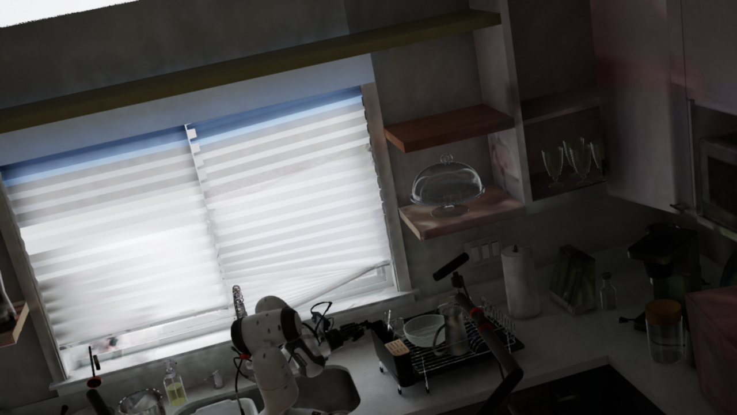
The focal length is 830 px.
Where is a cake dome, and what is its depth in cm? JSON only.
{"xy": [435, 189], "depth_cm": 308.9}
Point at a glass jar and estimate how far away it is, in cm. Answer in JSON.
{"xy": [665, 321], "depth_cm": 284.7}
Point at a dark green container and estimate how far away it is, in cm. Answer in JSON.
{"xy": [563, 289], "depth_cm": 342.7}
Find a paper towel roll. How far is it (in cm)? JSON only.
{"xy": [523, 267], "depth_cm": 333.4}
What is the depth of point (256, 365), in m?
2.425
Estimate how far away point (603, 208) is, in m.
3.609
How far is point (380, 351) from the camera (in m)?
3.132
